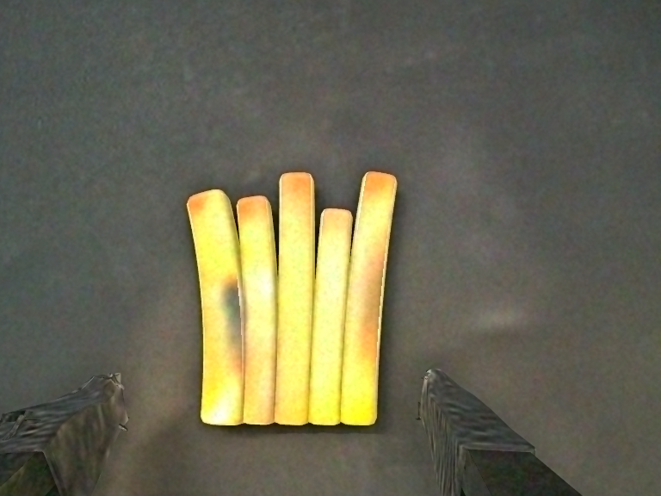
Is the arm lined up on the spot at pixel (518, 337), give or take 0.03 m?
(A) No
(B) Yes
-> (A) No
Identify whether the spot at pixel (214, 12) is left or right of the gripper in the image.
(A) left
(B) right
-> (A) left
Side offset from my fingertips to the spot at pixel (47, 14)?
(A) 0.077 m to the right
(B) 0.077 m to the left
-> (B) 0.077 m to the left
